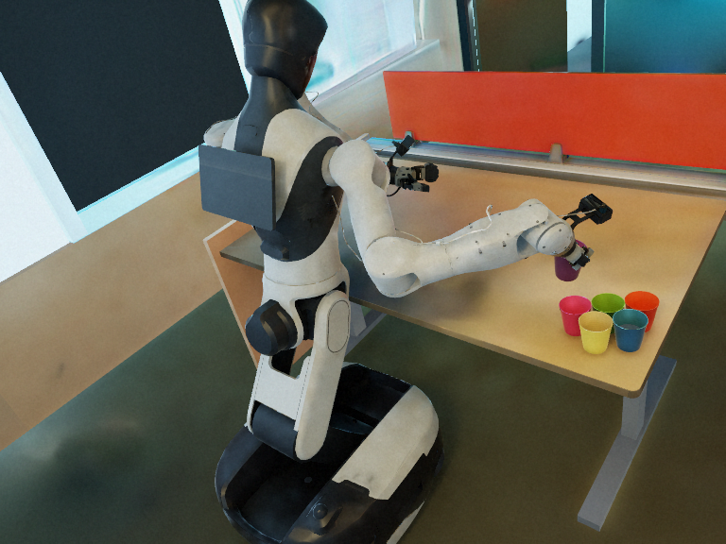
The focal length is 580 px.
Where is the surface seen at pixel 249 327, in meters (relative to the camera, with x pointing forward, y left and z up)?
(1.608, 0.316, -0.153)

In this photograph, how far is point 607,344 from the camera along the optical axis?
1.42 metres

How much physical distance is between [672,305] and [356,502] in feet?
3.34

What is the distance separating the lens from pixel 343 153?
1.35 meters

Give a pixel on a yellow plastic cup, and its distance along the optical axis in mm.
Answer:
[598,321], 1439 mm

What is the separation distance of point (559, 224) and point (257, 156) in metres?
0.68

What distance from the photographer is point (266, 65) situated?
1.35 metres

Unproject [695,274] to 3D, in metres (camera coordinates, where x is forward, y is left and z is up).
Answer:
(1.599, -0.915, -0.007)

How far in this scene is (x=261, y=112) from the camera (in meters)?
1.39

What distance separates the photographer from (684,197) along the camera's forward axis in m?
1.92

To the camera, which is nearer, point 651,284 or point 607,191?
point 651,284

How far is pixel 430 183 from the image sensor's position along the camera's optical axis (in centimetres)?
238.0

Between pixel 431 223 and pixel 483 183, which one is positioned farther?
pixel 483 183

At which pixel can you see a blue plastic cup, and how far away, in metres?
(633,327), 1.421 metres

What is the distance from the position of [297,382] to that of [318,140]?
707 mm

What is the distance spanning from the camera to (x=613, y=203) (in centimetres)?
197.6

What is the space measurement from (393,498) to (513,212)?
3.287 ft

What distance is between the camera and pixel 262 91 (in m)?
1.39

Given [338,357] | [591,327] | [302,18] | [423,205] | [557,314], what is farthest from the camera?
[423,205]

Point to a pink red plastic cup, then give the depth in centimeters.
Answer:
[571,321], 146.0 centimeters

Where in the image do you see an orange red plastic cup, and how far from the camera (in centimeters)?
[632,301], 147.3 centimeters
